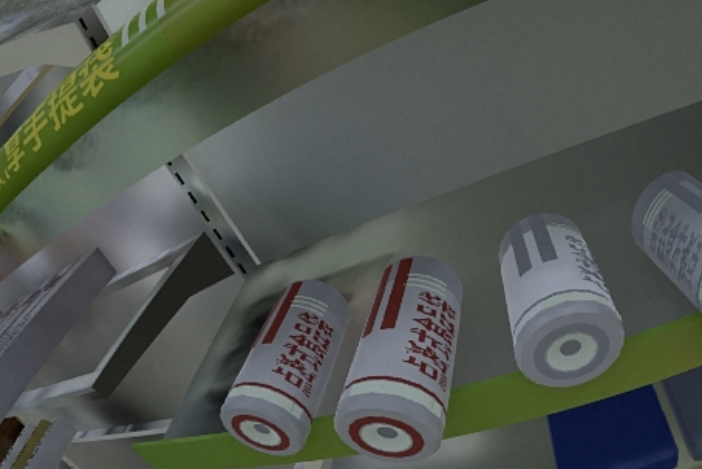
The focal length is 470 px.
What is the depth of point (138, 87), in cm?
18.0
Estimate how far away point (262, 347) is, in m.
0.269
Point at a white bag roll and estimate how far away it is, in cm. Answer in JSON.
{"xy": [382, 381], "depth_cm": 20.0}
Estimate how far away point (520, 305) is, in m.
0.204
